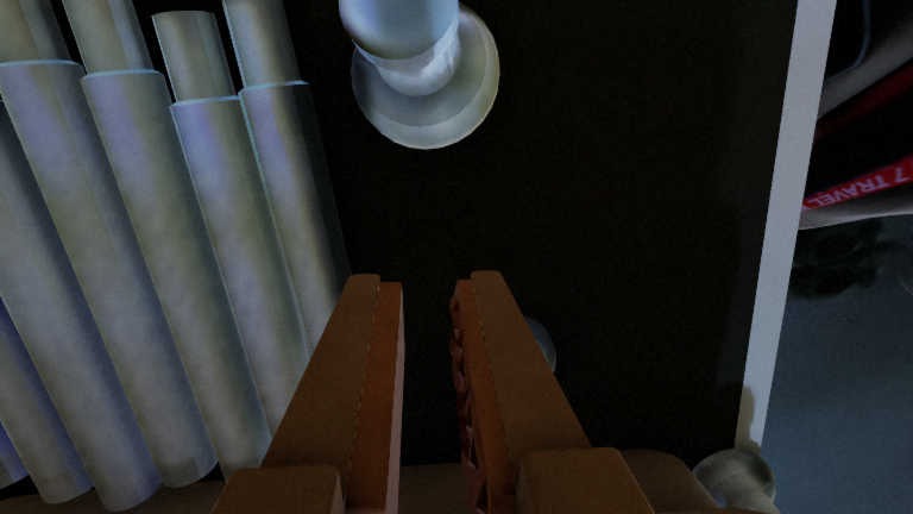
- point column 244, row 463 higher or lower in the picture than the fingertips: lower
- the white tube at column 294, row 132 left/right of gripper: left
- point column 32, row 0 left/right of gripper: left
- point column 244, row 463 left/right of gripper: left
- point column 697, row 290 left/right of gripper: right
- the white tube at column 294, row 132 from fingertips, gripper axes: left: 3.2 cm, then up: 1.6 cm, then forward: 6.2 cm
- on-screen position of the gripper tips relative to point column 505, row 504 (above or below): above
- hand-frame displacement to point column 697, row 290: right: 9.2 cm, then down: 4.1 cm, then forward: 7.3 cm
